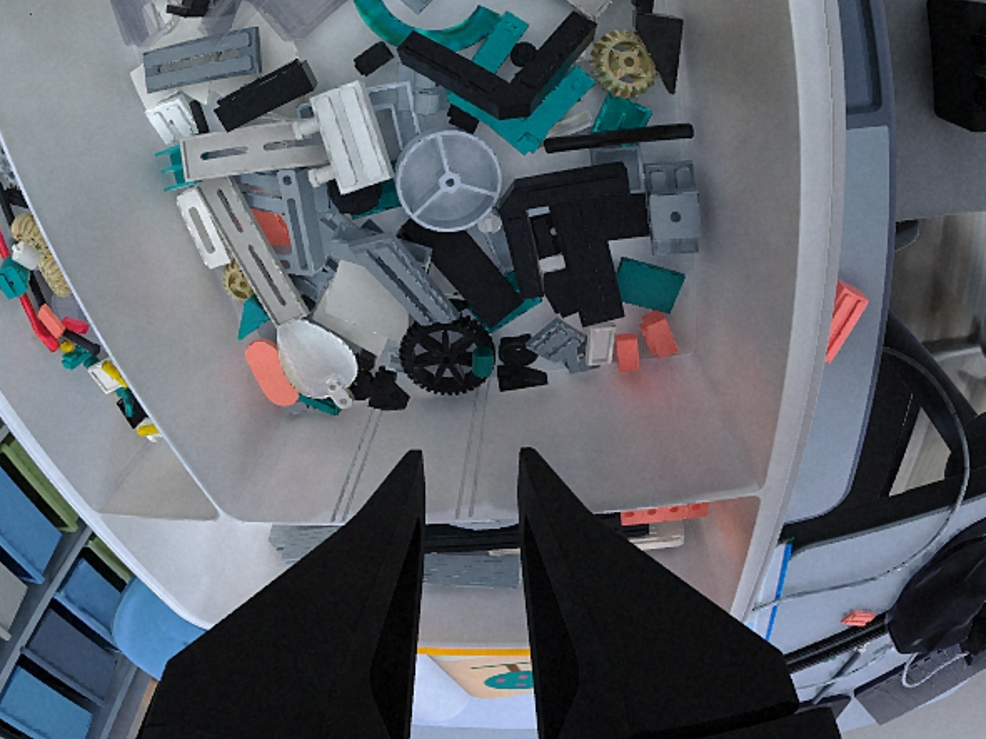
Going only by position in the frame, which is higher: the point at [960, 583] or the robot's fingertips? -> The robot's fingertips.
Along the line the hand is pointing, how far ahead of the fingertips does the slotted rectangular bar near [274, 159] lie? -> 0.083 m.
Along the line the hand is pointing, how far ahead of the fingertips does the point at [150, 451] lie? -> 0.093 m.
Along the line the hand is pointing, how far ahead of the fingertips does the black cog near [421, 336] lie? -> 0.087 m.
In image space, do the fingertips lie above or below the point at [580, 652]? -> Above.
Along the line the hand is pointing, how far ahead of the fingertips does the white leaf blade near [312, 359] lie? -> 0.096 m.
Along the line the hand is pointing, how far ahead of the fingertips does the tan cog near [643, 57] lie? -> 0.076 m.
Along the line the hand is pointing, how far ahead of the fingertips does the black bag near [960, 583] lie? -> 0.046 m.
